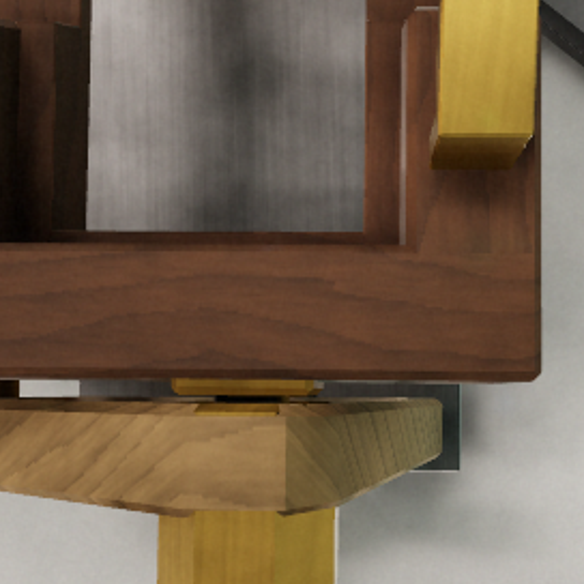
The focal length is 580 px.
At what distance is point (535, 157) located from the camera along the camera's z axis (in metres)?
0.070

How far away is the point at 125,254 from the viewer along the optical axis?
0.075 meters

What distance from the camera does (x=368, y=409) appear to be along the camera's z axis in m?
0.085

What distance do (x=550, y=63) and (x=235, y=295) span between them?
12.5cm

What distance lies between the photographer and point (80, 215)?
10.1 cm

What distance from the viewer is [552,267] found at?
0.472 feet

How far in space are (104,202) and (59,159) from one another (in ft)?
0.184

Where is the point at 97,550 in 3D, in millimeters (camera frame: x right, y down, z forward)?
(-48, 67, 147)

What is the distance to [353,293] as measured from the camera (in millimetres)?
70

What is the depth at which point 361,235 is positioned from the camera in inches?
3.38

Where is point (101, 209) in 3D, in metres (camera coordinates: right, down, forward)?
(-0.044, -0.018, 0.151)

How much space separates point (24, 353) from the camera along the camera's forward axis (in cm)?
7.4

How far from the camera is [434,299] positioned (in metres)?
0.069

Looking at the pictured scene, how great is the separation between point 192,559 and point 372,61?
0.073 meters

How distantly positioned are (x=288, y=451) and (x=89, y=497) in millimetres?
29

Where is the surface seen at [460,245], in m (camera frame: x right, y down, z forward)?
(0.021, -0.005, 0.070)
